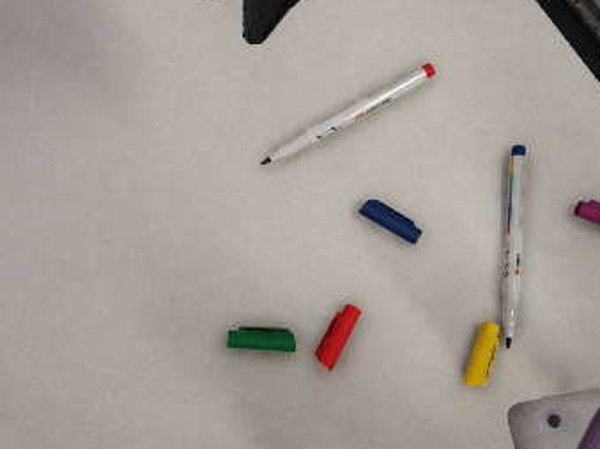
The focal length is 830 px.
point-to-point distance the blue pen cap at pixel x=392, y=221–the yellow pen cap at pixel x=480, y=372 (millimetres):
108
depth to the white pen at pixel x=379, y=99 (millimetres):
553
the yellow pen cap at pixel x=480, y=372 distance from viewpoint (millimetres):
507
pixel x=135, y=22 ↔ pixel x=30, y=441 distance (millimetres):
278
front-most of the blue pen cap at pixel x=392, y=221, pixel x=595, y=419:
pixel x=595, y=419
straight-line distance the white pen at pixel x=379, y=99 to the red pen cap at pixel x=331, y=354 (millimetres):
172
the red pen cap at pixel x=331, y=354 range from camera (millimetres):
502
